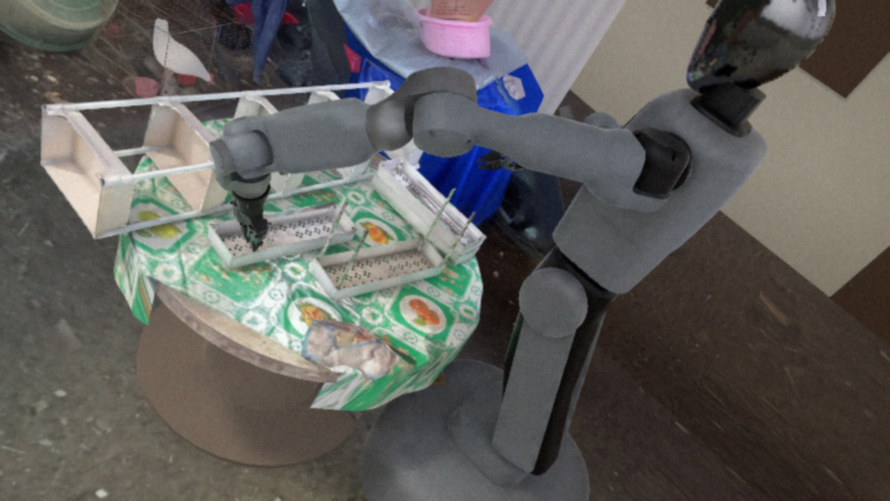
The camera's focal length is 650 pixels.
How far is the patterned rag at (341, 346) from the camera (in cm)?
133.3
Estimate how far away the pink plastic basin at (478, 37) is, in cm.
228.4
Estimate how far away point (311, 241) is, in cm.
146.0
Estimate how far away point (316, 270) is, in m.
1.42
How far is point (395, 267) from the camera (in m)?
1.57
